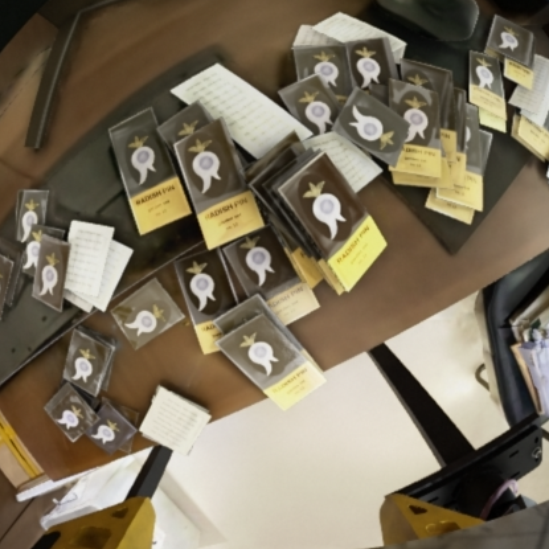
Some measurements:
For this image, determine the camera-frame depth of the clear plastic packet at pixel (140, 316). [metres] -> 0.268 metres.
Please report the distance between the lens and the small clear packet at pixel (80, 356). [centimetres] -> 26.6 centimetres.
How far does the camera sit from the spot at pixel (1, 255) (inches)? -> 9.5 inches.
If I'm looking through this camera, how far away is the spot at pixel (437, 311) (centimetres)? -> 26.9 centimetres.
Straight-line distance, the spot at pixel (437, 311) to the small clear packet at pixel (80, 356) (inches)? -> 12.9 inches.
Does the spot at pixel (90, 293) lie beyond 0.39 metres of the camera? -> No.
